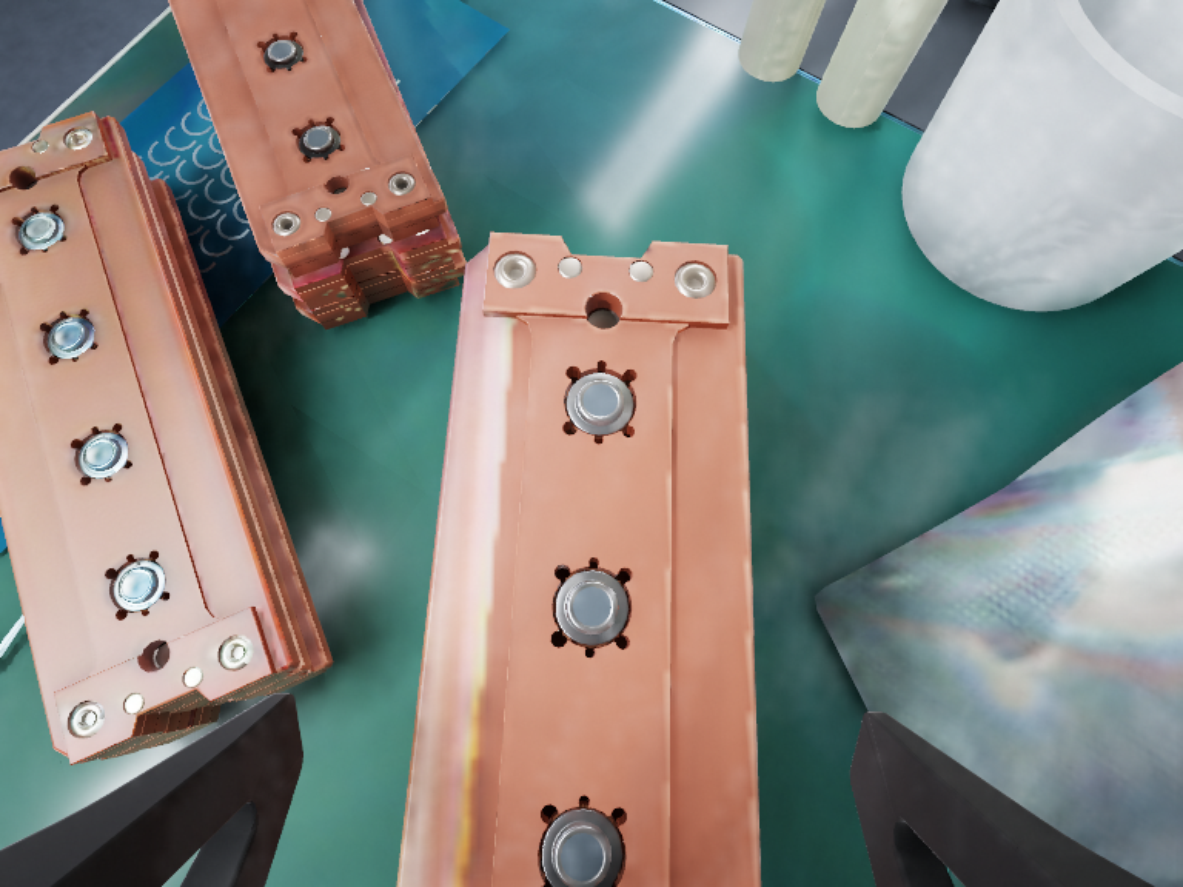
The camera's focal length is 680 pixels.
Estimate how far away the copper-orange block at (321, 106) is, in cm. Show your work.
True size: about 6.0 cm
Endpoints: (220, 143), (391, 81)
Size in the image = sqrt((391 - 220)^2 + (143 - 81)^2) = 182 px
Depth = focal length * true size / size in the image = 680 * 6.0 / 182 = 22.4 cm
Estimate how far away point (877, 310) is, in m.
0.265
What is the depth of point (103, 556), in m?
0.184
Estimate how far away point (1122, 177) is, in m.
0.195
